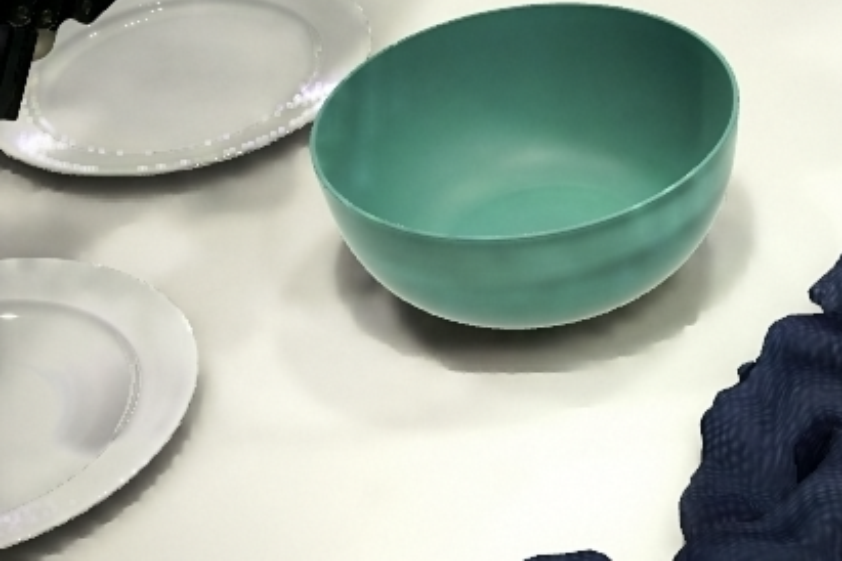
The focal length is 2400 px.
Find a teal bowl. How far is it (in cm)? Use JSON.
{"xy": [543, 101], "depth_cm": 102.5}
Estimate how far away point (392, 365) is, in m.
0.934
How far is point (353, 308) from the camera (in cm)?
96.7
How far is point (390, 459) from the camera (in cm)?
88.8
